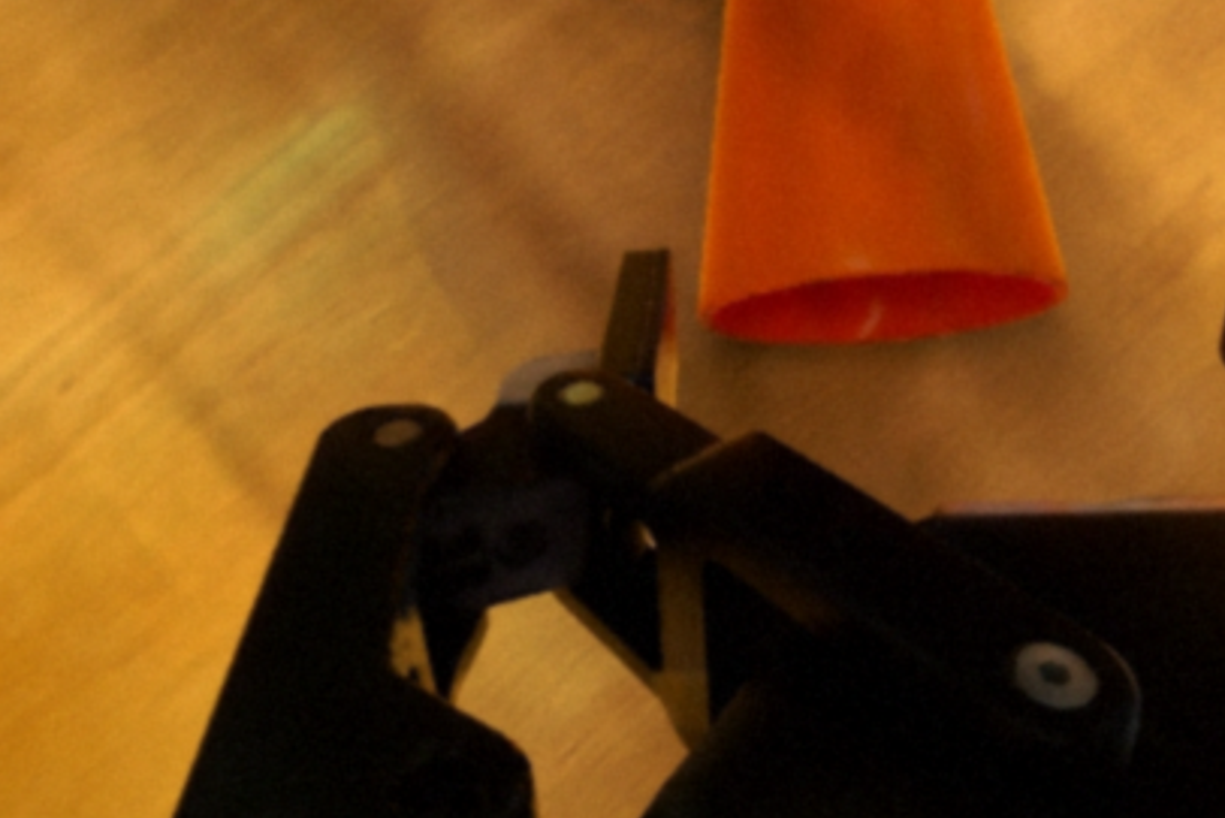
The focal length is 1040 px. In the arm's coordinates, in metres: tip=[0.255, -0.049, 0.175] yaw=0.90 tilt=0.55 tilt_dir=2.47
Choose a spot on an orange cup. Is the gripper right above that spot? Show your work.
Orange cup: pixel (909, 104)
Spot straight below the gripper: (862, 305)
Gap right in the picture: about 0.002 m
Gap up in the picture: about 0.033 m
Picture right, in the arm's axes = (cos(yaw), sin(yaw)) = (cos(0.90), sin(0.90)) = (0.622, 0.783)
Picture up, in the arm's axes = (-sin(yaw), cos(yaw)) = (-0.783, 0.622)
Move = gap right * picture right + gap up * picture up = 0.002 * (0.622, 0.783) + 0.033 * (-0.783, 0.622) = (-0.025, 0.022) m
New position = tip + move = (0.255, -0.049) + (-0.025, 0.022) = (0.230, -0.027) m
Length of the move = sqrt((-0.025)^2 + 0.022^2) = 0.033 m
Lined up (within 0.02 m)? 0.033 >= 0.02, so no
